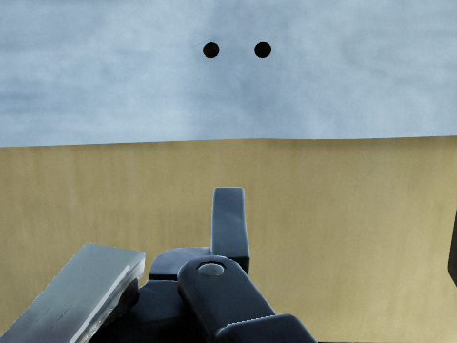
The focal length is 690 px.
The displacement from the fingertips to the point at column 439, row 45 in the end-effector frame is 2.2 inches to the right, 0.7 inches up and 5.2 inches forward.
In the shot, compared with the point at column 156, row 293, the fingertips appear higher.
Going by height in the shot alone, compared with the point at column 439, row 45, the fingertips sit lower.
